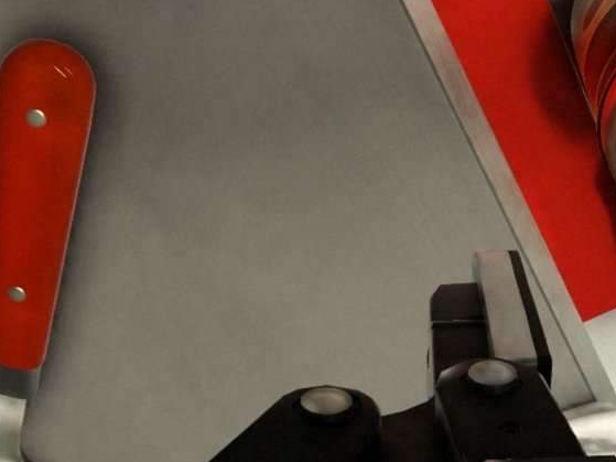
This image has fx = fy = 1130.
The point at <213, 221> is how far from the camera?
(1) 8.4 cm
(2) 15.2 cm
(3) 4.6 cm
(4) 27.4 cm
4
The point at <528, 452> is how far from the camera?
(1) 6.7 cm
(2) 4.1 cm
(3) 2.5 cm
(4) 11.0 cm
4
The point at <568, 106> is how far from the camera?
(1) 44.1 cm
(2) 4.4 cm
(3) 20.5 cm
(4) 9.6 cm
1
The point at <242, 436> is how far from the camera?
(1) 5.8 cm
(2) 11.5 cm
2
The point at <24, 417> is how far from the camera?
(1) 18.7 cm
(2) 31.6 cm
2
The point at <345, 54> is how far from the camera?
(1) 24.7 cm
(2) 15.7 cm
1
